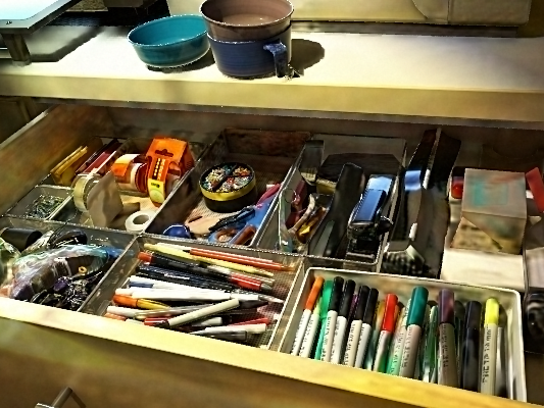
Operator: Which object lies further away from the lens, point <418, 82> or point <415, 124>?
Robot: point <415, 124>
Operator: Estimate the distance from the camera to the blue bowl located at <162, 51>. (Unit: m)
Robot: approx. 0.705 meters
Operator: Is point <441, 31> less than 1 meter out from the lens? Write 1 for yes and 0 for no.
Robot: 1
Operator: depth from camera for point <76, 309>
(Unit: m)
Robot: approx. 0.662 meters
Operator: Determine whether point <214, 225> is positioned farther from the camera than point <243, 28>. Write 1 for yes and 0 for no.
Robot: 1
